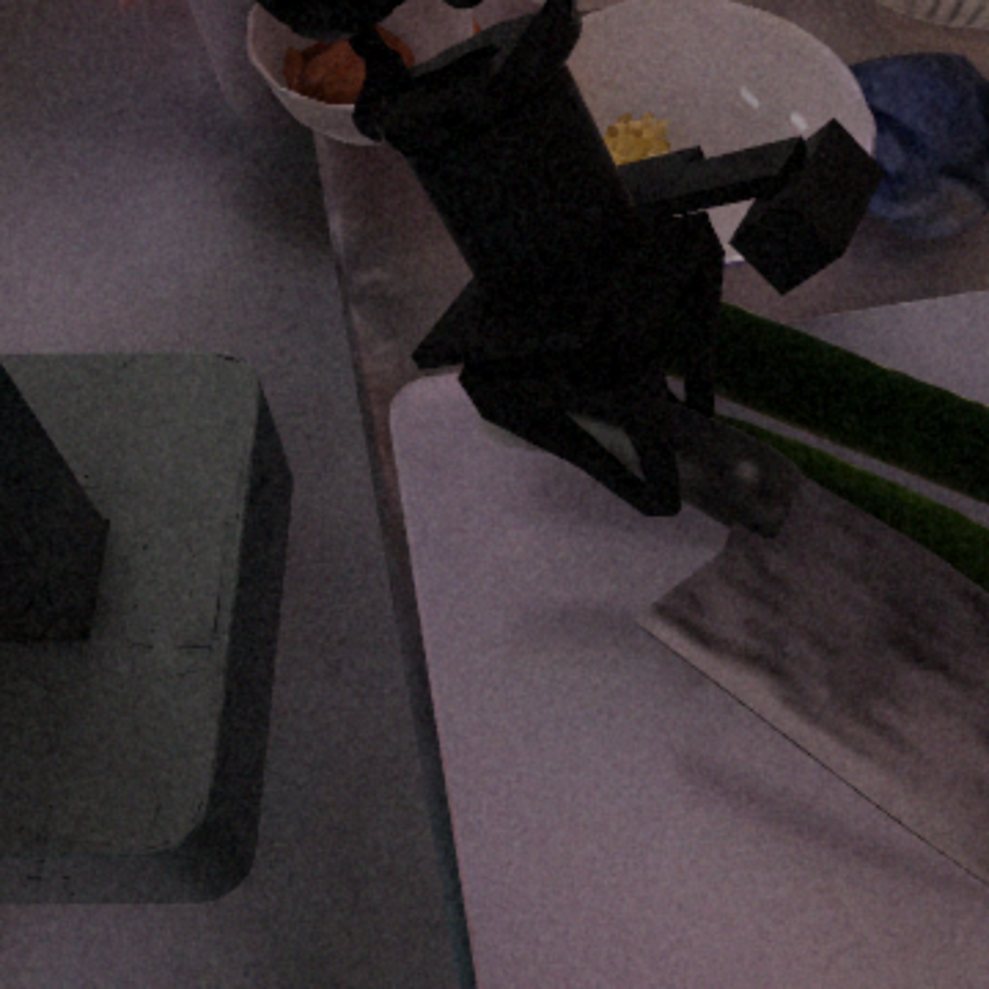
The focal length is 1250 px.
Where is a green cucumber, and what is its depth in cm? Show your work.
Position in the image: (962, 429)
Opposite edges: (939, 486), (973, 401)
Size in the image = √((973 − 939)² + (486 − 401)²) = 92 px
Actual size ≈ 3.9 cm
Depth = focal length × actual size / size in the image = 1250 × 3.9 / 92 = 53.0 cm
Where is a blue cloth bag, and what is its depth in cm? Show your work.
Position in the image: (916, 122)
Opposite edges: (924, 52), (949, 235)
Size in the image = √((949 − 924)² + (235 − 52)²) = 185 px
Actual size ≈ 9.6 cm
Depth = focal length × actual size / size in the image = 1250 × 9.6 / 185 = 64.9 cm
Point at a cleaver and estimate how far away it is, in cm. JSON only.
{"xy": [798, 553], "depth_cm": 43.7}
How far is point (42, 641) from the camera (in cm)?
110.1
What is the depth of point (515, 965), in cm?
45.3
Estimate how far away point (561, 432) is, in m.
0.428
